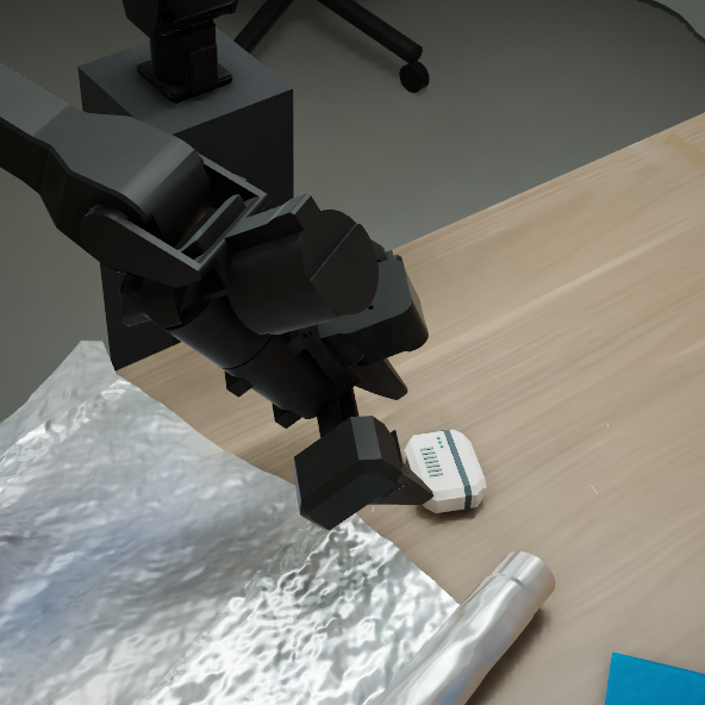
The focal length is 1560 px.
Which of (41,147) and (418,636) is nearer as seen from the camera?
(41,147)

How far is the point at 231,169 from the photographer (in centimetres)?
140.1

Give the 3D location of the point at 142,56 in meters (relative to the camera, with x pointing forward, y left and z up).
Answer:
(1.424, 0.192, 0.270)

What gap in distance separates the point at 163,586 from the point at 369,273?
24.8cm

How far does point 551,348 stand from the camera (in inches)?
44.90

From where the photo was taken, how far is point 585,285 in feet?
3.920

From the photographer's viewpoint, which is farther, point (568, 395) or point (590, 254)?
point (590, 254)

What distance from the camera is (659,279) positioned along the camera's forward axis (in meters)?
1.202

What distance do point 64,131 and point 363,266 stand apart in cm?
17.9

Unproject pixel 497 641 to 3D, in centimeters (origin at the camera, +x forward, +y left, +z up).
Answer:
(90.2, -8.4, -16.7)

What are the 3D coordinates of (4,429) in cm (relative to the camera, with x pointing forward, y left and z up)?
(104.3, 23.3, -5.1)

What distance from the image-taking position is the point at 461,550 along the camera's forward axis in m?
0.996

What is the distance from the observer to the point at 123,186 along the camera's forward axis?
821mm

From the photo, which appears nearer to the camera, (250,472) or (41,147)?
(41,147)

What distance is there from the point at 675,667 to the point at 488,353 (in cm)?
29.6

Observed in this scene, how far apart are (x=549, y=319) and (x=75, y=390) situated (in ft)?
1.158

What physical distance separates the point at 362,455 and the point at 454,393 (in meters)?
0.250

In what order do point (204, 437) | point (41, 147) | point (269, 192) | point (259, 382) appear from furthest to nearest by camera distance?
point (269, 192), point (204, 437), point (259, 382), point (41, 147)

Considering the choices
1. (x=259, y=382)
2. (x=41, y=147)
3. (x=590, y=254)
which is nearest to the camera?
(x=41, y=147)

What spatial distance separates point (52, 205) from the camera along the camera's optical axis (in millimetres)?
851

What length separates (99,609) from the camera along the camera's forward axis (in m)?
0.920

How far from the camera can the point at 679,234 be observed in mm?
1245

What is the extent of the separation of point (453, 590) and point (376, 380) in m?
0.143
